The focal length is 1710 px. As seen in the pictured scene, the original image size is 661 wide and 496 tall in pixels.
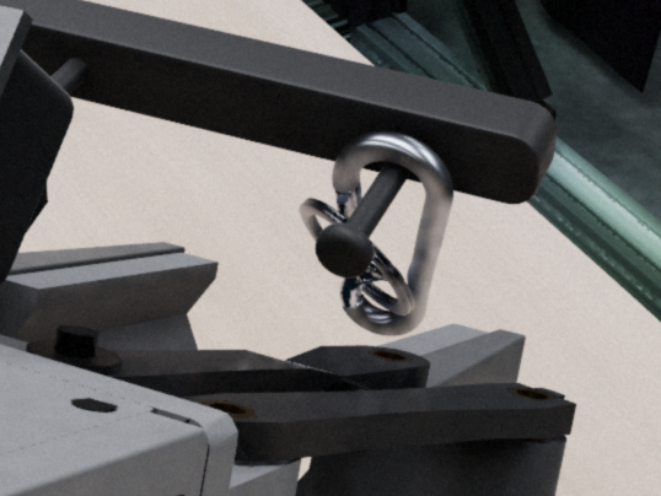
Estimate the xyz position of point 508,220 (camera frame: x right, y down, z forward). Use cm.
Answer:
(6.0, -0.9, 57.8)

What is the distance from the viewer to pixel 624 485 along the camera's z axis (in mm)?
485

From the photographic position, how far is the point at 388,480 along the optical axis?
0.700ft

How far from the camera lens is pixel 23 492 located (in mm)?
129

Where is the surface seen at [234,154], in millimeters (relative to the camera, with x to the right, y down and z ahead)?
(-34, -33, 606)

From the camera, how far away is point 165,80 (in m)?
0.34

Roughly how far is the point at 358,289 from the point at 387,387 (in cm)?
12.9

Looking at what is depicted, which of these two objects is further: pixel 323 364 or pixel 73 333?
pixel 323 364

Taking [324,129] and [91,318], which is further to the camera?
[324,129]

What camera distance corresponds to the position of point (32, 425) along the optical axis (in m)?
0.15

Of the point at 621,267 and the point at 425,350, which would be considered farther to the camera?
the point at 621,267

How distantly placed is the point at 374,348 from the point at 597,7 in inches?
62.05

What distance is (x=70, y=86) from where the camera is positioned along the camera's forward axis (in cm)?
34.1

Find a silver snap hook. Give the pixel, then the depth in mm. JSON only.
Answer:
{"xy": [382, 143], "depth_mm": 315}

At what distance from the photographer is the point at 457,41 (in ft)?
6.02

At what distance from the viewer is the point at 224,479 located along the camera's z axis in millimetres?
161

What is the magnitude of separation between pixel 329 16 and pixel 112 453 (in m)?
1.64
